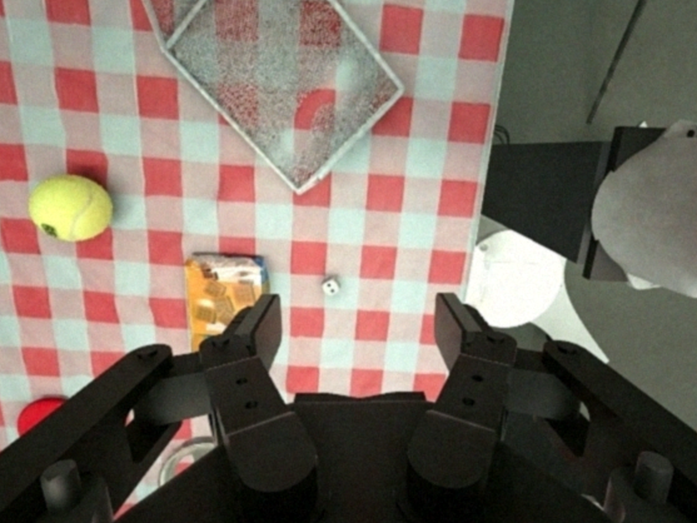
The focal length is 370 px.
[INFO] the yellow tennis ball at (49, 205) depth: 34.9 centimeters
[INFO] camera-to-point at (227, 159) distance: 39.7 centimeters
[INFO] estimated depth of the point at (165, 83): 37.6 centimeters
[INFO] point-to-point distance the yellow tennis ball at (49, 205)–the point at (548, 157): 58.0 centimeters
